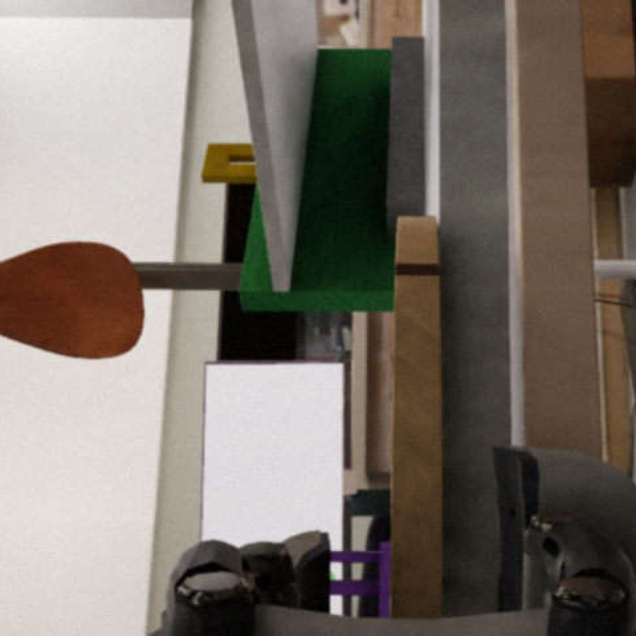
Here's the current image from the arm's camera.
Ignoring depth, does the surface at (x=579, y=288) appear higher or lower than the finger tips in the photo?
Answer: Higher
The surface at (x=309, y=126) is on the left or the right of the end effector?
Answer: Left
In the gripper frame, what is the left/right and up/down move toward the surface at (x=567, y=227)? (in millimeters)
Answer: Right by 36 mm; up by 71 mm
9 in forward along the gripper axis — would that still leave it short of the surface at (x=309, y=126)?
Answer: Yes
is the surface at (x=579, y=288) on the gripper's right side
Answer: Yes
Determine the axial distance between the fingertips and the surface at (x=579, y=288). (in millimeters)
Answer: 27 mm
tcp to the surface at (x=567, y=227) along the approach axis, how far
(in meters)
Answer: 0.032 m
